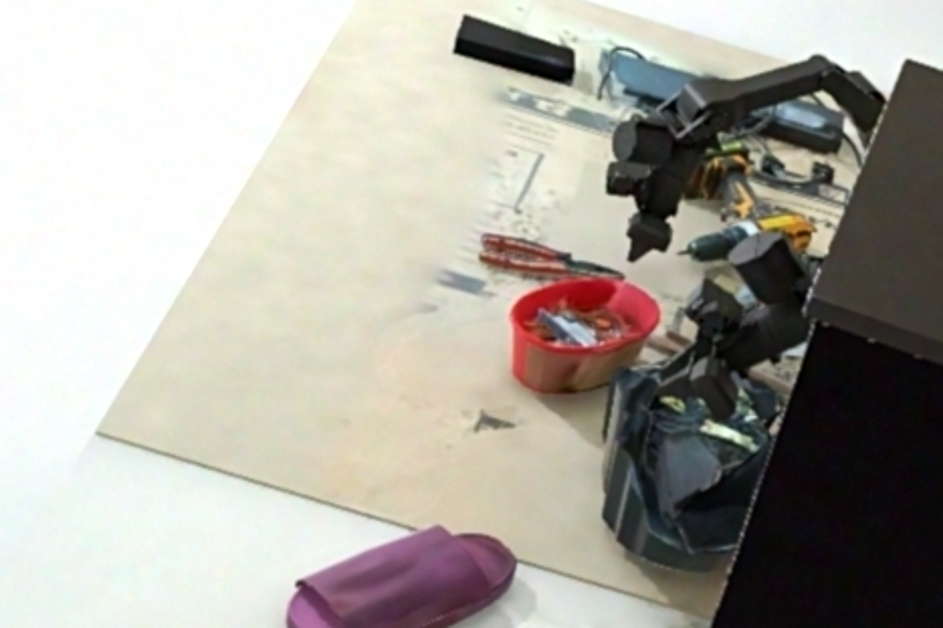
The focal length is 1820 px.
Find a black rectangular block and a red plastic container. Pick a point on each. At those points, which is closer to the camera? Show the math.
Black rectangular block: at (554, 61), depth ≈ 310.0 cm
Red plastic container: at (526, 358), depth ≈ 235.9 cm
Compare the depths: 235.9 < 310.0
Closer: red plastic container
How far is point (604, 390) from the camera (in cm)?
243.5
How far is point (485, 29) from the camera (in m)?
3.136
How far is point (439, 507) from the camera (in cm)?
216.3
